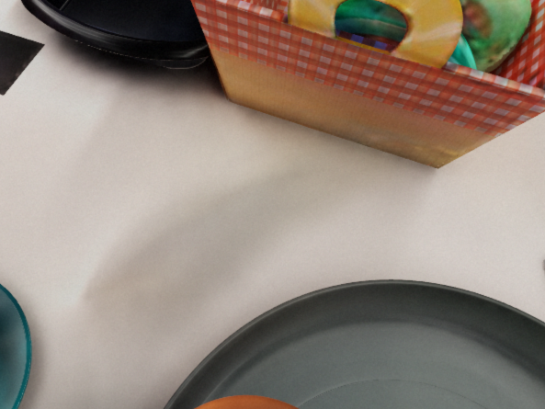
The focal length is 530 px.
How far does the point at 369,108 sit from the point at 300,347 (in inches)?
5.31

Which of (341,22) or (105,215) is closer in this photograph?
(341,22)

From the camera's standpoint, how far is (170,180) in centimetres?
31.2

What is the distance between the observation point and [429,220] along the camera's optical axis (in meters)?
0.319

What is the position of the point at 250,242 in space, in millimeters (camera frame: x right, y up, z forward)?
(-13, -21, 298)

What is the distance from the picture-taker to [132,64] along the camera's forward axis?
1.160 ft

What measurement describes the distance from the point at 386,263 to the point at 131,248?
0.142 metres

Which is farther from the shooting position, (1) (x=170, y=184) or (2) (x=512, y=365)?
(1) (x=170, y=184)

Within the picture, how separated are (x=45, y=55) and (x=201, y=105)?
11.4 centimetres

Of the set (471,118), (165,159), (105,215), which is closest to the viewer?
(471,118)

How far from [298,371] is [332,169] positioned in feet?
0.414

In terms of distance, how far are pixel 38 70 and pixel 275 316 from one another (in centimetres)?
23.3

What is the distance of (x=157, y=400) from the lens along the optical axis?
252 mm

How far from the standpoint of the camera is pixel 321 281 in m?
0.292

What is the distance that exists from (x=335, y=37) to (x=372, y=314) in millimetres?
137

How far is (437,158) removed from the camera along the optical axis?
0.326 m

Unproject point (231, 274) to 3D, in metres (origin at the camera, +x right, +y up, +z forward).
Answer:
(-0.023, -0.038, 0.288)

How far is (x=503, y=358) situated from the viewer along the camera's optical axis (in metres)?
0.273

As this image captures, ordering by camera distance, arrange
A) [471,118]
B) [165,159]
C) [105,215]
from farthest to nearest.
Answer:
[165,159]
[105,215]
[471,118]

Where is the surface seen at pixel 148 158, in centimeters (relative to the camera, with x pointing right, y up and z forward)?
(-7.6, 2.8, 31.8)

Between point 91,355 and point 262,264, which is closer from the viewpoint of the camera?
point 91,355

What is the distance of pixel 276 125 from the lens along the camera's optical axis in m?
0.341

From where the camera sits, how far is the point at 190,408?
0.747 ft
